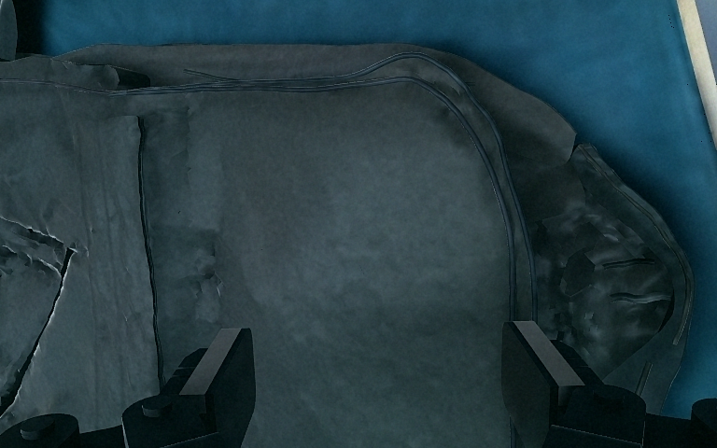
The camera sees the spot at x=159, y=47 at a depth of 25.7 cm.
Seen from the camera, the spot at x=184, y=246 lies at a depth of 24.9 cm.
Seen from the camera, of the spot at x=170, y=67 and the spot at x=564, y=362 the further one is the spot at x=170, y=67.
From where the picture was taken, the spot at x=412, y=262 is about 20.0 cm away.
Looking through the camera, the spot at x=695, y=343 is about 21.0 cm away.
